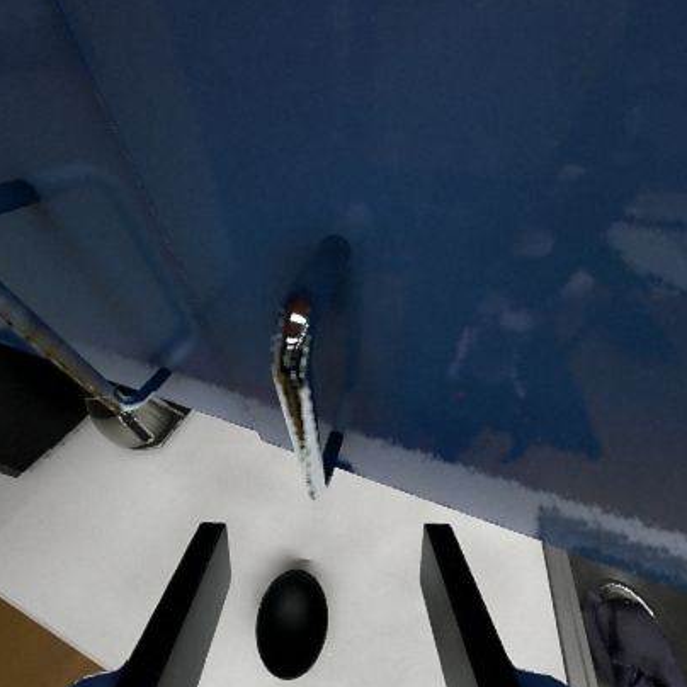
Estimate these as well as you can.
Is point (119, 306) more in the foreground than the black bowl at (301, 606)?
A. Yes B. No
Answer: A. Yes
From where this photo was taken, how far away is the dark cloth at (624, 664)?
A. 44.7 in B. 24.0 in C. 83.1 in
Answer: B. 24.0 in
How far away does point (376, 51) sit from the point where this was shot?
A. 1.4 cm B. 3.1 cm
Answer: B. 3.1 cm
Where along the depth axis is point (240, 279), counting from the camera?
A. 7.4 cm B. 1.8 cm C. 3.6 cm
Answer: A. 7.4 cm
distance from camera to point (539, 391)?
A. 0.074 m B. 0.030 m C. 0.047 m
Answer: A. 0.074 m
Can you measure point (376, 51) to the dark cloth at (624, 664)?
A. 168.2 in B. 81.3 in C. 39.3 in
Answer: C. 39.3 in
